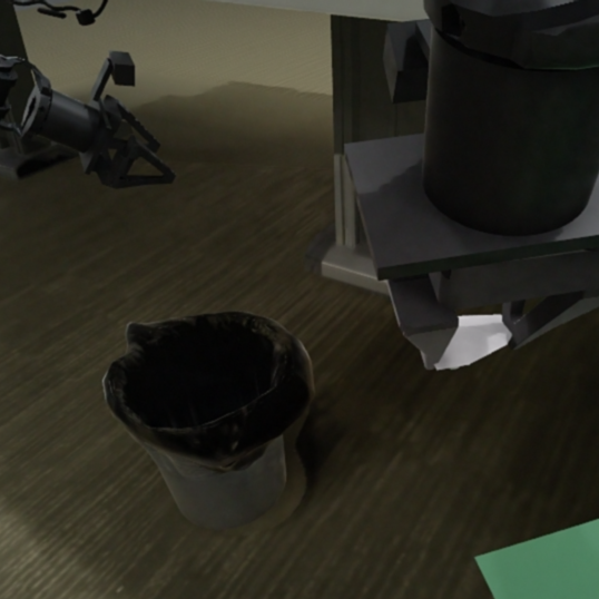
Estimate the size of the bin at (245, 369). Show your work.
True size ≈ 27.7 cm
Edges: (172, 496), (234, 310)
Size in the image = √((234 - 172)² + (496 - 310)²) = 196 px
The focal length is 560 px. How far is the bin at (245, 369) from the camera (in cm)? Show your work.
Distance from the camera = focal length · true size / size in the image = 560 · 27.7 / 196 = 79.1 cm
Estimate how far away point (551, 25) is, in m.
0.119
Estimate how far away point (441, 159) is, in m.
0.171
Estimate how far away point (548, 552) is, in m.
0.266
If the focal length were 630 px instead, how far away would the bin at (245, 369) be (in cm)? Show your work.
Distance from the camera = focal length · true size / size in the image = 630 · 27.7 / 196 = 89.0 cm
